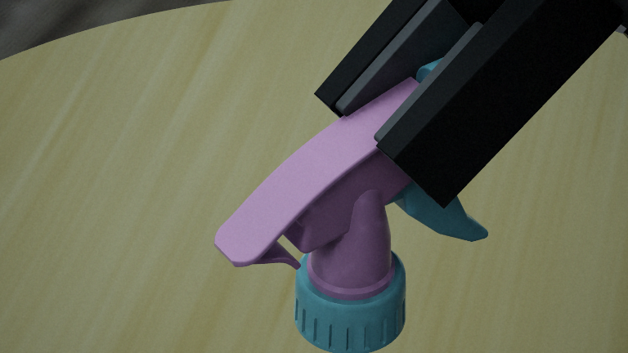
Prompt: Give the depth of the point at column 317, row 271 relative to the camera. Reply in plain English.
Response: The point at column 317, row 271 sits about 42.9 cm away.

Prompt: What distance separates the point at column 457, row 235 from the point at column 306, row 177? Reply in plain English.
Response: Looks like 5.9 cm.

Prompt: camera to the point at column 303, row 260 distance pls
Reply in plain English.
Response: Approximately 43.9 cm.

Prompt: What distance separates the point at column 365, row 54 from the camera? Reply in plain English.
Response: It's roughly 41.3 cm from the lens.

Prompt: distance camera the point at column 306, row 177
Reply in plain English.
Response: Roughly 40.5 cm.

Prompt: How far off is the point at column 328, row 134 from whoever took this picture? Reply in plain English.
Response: 41.0 cm from the camera.

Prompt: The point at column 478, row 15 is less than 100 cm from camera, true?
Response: Yes.

